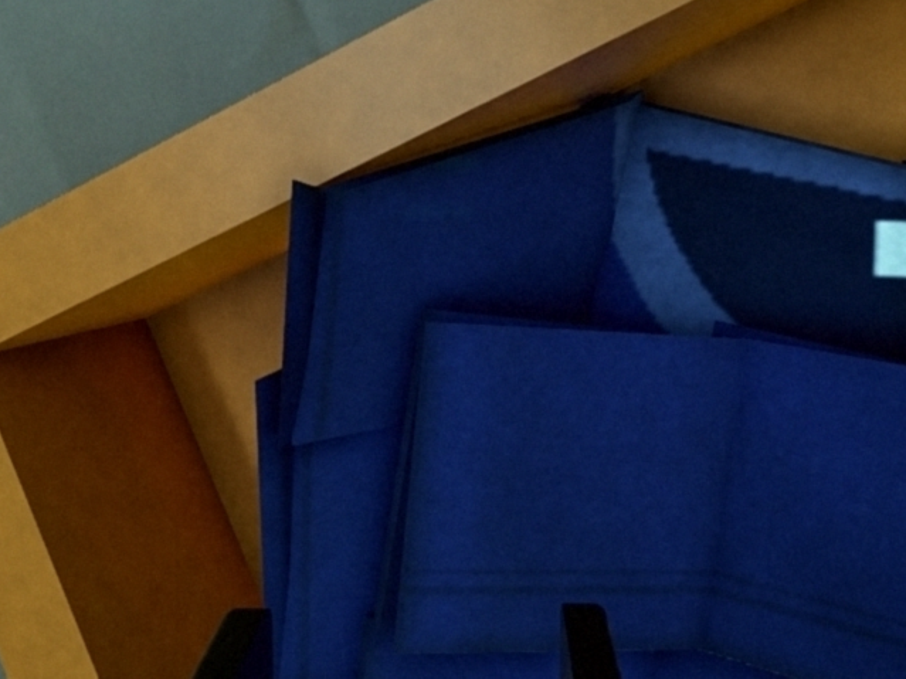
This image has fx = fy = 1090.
### what sideways move puts the gripper in line with point (60, 126)?
left 11.1 cm

### How far vertically does point (60, 126) sit from the gripper's forward line, in the gripper's own frame?
up 7.9 cm

### What's the approach distance from the fingertips to point (60, 126)?
15.5 cm

